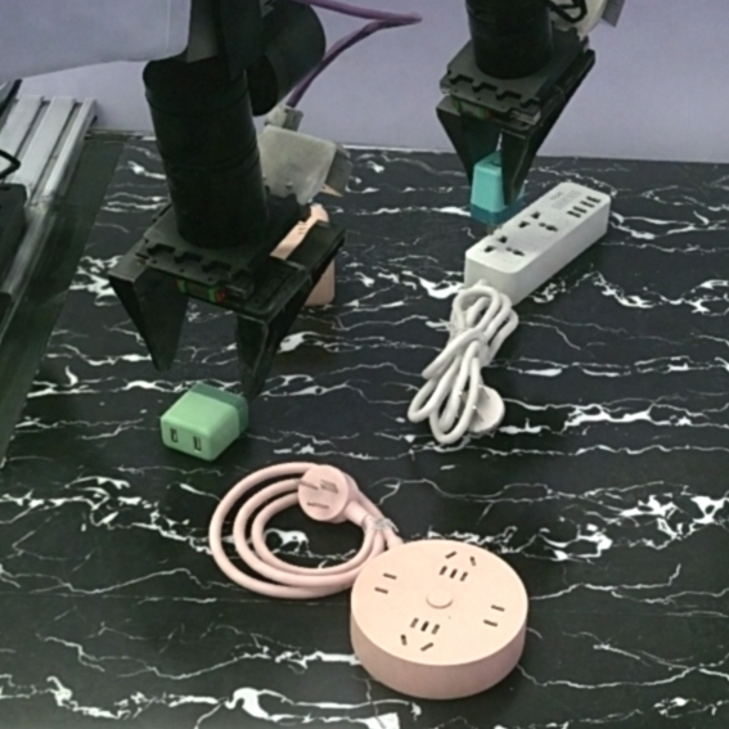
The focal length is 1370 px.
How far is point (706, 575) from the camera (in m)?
0.85
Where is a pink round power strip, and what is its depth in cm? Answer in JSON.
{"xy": [399, 599], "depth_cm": 77.5}
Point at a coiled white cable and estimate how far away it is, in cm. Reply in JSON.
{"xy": [487, 404], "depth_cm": 92.3}
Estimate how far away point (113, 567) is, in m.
0.82
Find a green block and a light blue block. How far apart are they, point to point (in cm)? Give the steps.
Green block: at (206, 437), depth: about 88.9 cm
Light blue block: at (489, 189), depth: about 102.6 cm
Difference across the image: about 26.6 cm
Depth difference = 102.6 - 88.9 = 13.7 cm
Total distance = sqrt(difference across the image^2 + depth difference^2) = sqrt(26.6^2 + 13.7^2) = 29.9 cm
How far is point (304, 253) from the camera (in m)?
0.86
